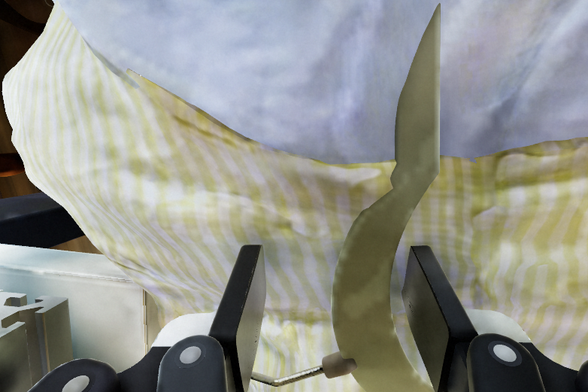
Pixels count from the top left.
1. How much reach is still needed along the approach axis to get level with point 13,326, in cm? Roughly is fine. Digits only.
1
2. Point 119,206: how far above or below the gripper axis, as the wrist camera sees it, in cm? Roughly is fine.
up by 2
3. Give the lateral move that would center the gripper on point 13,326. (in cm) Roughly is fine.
left by 14
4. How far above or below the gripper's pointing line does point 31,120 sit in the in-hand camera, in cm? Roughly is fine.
up by 4
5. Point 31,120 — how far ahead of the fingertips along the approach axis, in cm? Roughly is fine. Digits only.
3
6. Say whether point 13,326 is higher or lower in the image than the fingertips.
lower
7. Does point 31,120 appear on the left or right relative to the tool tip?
left
